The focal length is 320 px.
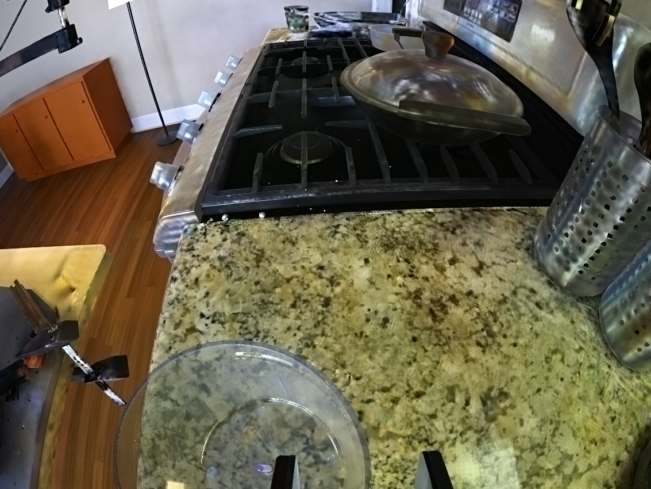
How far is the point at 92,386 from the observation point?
1.061 m

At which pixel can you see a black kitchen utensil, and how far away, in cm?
[593,29], 17.8 cm

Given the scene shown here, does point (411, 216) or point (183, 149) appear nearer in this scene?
point (411, 216)

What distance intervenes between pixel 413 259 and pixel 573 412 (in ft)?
0.757

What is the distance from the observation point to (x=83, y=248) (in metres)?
0.428

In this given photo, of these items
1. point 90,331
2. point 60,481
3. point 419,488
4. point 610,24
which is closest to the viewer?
point 419,488

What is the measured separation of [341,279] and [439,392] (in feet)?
0.469

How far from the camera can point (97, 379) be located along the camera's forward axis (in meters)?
0.329

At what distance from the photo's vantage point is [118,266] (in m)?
1.498

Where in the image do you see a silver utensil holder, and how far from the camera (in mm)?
[611,146], 182 mm

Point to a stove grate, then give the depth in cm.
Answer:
(352,187), 36.7 cm

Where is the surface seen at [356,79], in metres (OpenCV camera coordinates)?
(0.041, -0.226, 0.394)

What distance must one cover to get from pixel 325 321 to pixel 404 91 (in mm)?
277

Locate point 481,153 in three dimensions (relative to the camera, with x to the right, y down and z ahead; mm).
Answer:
(217, -128, 395)

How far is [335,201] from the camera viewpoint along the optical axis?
0.369 metres

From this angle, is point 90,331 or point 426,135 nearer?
point 426,135

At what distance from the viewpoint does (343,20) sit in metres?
0.982

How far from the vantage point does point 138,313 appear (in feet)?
4.289

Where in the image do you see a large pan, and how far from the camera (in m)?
[454, 132], 0.339 m

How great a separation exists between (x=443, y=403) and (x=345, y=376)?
0.283ft

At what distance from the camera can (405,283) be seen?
12.05 inches
